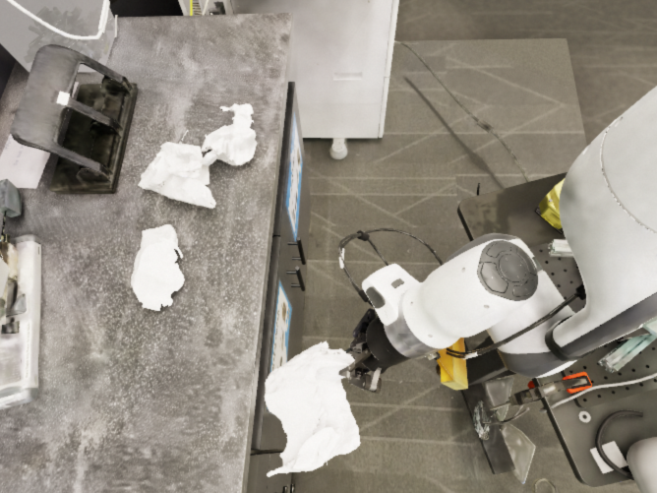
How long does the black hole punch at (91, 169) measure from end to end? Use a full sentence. The actual length of the black hole punch at (91, 169) is close to 10.6 inches.
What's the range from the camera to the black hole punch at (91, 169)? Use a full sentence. The camera is separated from the black hole punch at (91, 169) by 30.4 inches.
